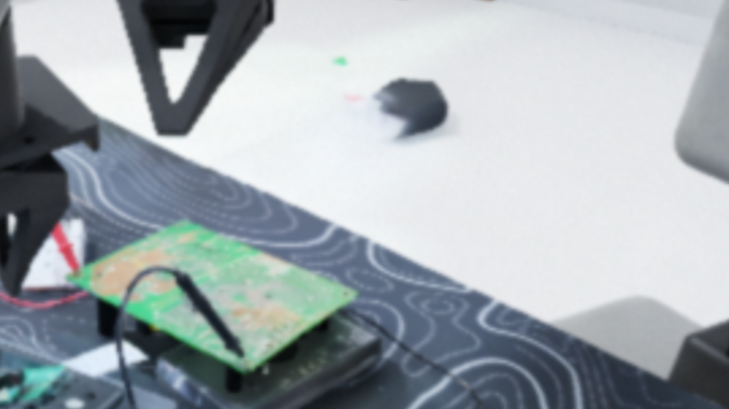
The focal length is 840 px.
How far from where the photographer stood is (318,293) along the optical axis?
0.510 m

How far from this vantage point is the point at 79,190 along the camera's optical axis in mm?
690

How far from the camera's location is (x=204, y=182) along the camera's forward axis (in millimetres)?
738

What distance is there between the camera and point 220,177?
753mm

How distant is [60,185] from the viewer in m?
0.323

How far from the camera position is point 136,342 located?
0.517m

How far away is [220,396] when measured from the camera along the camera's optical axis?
0.451 metres

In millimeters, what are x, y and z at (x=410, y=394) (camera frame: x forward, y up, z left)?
(519, -115, -25)

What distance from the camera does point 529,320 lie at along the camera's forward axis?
61.6 centimetres

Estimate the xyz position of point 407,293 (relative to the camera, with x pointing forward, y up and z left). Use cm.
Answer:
(62.3, -6.5, -2.8)

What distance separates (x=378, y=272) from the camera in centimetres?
64.4
